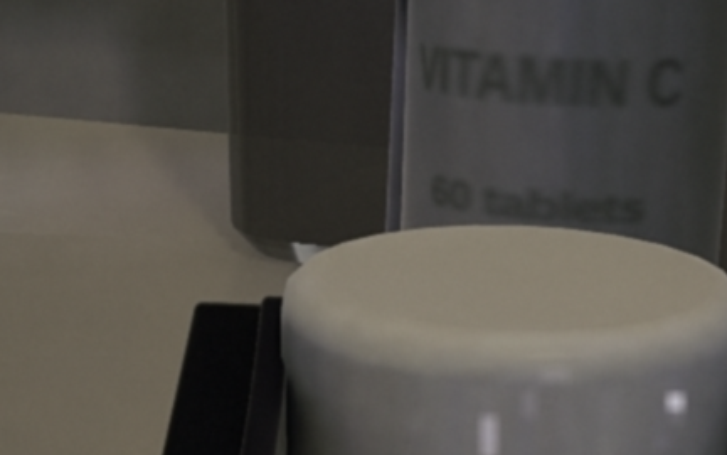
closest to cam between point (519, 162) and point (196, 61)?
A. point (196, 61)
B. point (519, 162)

B.

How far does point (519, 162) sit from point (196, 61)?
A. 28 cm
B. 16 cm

A.

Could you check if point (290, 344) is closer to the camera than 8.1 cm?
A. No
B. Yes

A.

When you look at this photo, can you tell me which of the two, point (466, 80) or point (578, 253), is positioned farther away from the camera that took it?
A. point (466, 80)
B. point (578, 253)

A.

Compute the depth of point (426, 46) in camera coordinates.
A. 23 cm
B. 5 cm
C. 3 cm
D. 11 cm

A.

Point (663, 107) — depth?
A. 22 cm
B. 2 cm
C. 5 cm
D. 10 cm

A.

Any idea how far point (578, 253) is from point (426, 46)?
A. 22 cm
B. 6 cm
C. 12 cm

C.

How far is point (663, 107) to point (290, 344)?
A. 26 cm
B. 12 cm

B.

